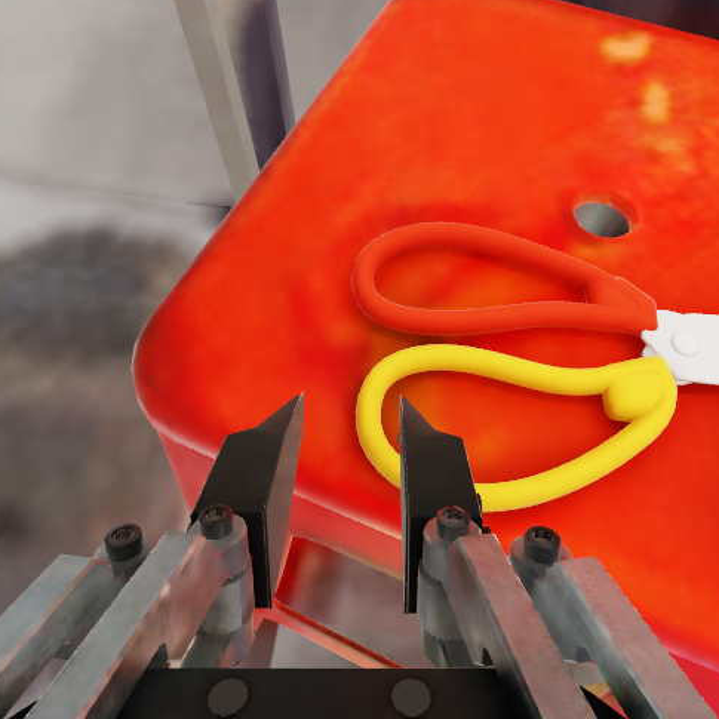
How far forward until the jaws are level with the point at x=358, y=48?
Approximately 15.7 cm.
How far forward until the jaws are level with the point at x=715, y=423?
Approximately 2.0 cm.
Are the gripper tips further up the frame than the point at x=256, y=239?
No.
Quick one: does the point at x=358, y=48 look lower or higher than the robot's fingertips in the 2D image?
In the 2D image, the point at x=358, y=48 appears higher than the robot's fingertips.
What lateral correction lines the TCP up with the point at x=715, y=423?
Approximately 11.3 cm to the right.
